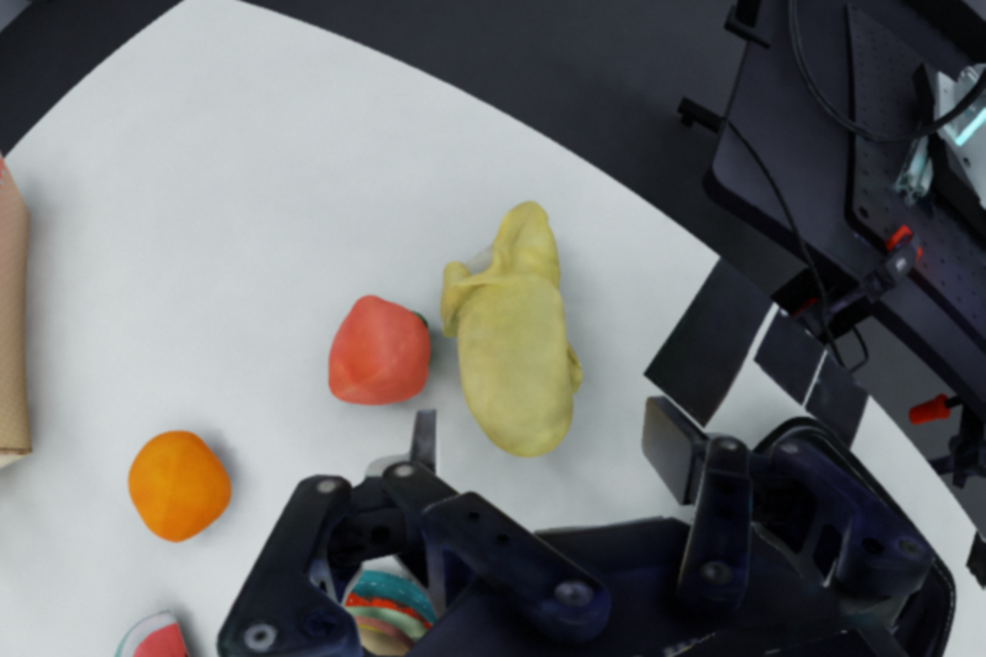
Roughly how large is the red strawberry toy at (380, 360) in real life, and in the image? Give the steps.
Real size ≈ 5.2 cm
Endpoints: (380, 298), (380, 405)
Size in the image = 405 − 298 = 107 px
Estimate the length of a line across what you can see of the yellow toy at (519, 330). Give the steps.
Real size ≈ 4.8 cm
Endpoints: (457, 343), (564, 322)
Size in the image = √((564 − 457)² + (343 − 322)²) = 109 px
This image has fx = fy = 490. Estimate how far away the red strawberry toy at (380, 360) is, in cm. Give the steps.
Distance from the camera = focal length × real size ÷ size in the image = 490 × 5.2 ÷ 107 = 23.8 cm
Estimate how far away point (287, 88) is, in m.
0.341
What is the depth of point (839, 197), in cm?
27.9
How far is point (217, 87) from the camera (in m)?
0.350
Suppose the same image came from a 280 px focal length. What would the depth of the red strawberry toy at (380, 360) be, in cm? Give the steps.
Distance from the camera = focal length × real size ÷ size in the image = 280 × 5.2 ÷ 107 = 13.6 cm
